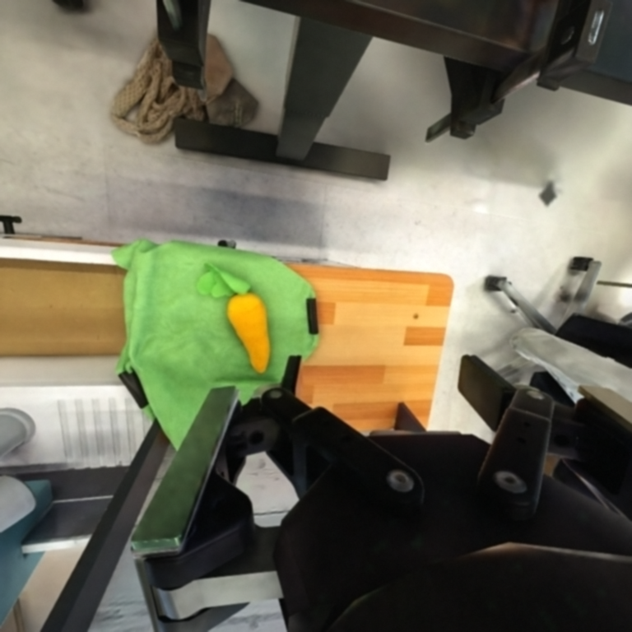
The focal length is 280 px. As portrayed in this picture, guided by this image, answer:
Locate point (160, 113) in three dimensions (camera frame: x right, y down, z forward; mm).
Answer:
(-407, -531, 743)

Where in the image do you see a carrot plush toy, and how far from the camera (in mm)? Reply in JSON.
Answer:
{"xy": [242, 305], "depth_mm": 316}

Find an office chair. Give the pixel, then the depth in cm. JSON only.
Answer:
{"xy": [588, 281], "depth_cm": 105.2}

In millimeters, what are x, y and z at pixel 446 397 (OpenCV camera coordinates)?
(541, 336, 1175)

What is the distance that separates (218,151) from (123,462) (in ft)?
2.48

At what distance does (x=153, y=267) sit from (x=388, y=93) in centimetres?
90.6

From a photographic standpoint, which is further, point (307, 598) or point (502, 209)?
point (502, 209)

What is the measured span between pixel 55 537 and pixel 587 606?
16.86 inches

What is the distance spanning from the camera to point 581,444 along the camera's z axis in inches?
4.07

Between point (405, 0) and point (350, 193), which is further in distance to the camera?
point (350, 193)

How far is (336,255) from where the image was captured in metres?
0.94

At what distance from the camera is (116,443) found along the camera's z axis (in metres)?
0.37

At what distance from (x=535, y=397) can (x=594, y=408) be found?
0.02m

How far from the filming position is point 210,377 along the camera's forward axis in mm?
351

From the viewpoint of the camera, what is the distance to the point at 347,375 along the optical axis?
0.41 meters

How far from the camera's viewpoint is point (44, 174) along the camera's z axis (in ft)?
2.42

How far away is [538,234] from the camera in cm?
107.0

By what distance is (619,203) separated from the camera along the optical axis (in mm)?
1106

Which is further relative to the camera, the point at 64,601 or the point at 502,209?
the point at 502,209
